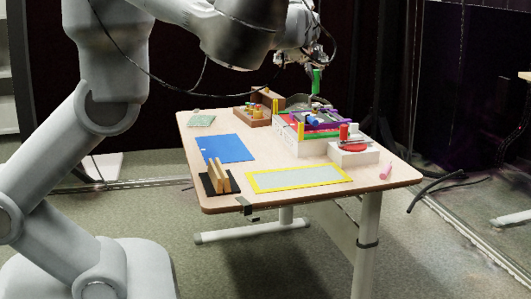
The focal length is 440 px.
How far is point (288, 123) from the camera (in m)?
1.38
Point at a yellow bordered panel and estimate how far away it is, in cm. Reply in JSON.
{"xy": [279, 183], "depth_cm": 108.9}
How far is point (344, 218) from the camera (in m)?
1.38
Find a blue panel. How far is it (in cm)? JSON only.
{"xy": [236, 149], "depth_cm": 129.6}
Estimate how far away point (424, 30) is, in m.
2.67
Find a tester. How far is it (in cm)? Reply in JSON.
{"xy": [338, 146], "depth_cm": 122.6}
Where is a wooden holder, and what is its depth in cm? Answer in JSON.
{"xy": [225, 180], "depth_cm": 101.1}
